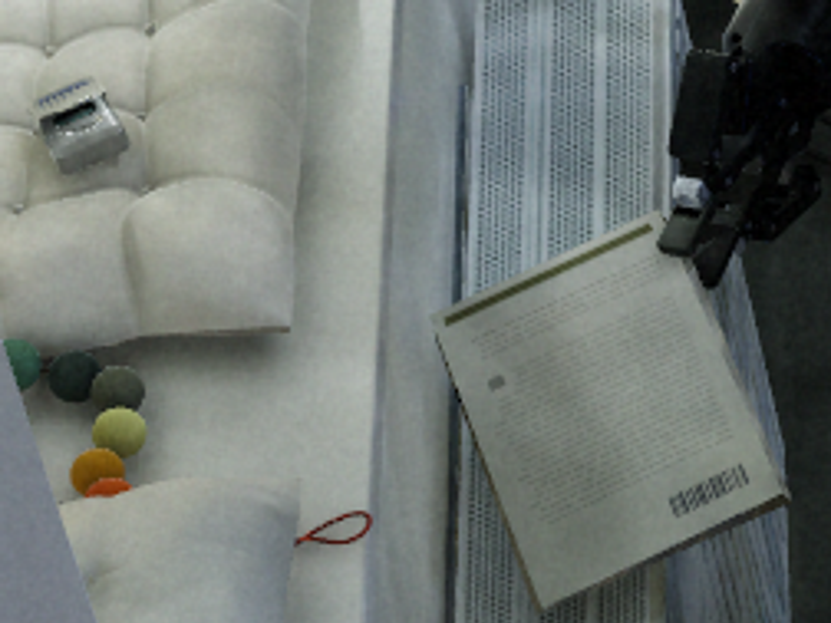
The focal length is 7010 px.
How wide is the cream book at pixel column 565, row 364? roughly 0.14 meters
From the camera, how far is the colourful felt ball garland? roughly 3.52 meters
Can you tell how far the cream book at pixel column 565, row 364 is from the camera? roughly 3.73 meters
